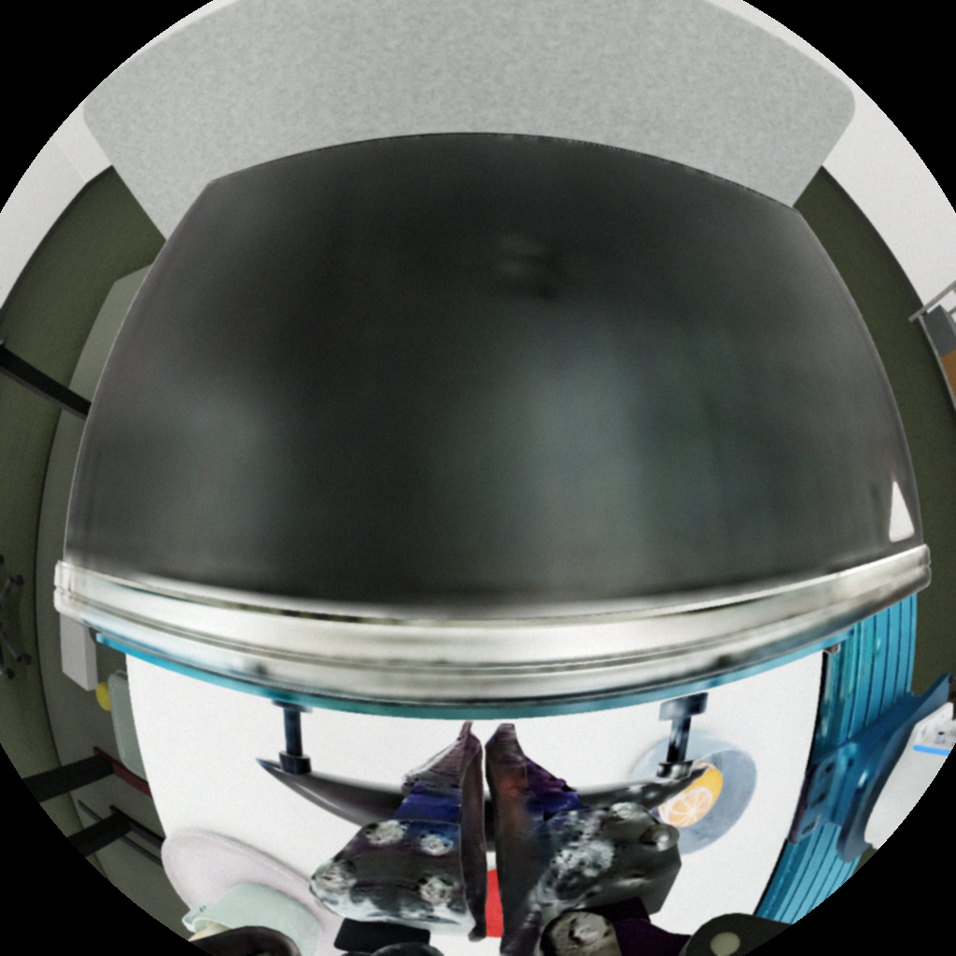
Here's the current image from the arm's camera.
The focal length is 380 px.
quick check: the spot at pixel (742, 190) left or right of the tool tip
Right
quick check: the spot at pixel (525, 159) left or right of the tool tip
Right
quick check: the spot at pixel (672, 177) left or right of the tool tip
Right
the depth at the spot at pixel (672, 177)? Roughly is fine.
13 centimeters
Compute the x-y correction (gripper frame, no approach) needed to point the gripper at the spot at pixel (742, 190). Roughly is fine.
15 centimeters right, then 25 centimeters up
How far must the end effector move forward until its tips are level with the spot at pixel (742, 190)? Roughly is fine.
1 centimeter
